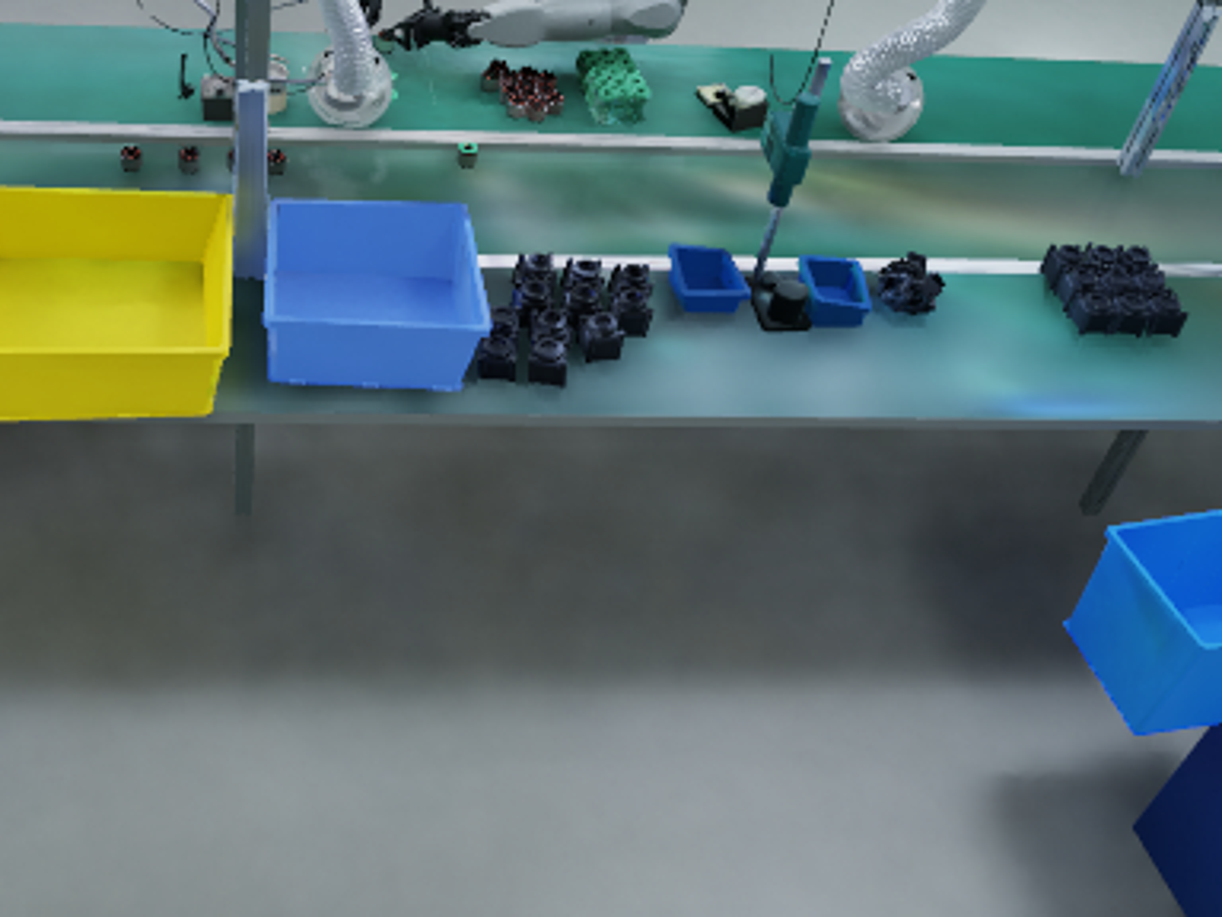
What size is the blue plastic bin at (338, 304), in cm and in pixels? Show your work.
Actual span: about 40.0 cm
Opposite edges: (264, 294), (486, 294)
Span in pixels = 486 - 264 = 222 px
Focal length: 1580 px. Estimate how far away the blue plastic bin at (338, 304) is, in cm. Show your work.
Distance = focal length * actual span / span in pixels = 1580 * 40.0 / 222 = 284.7 cm
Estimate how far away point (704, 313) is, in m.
3.133
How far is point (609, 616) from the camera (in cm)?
352.9
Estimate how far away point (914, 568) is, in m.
3.716
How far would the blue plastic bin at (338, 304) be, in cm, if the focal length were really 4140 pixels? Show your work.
Distance = focal length * actual span / span in pixels = 4140 * 40.0 / 222 = 745.9 cm
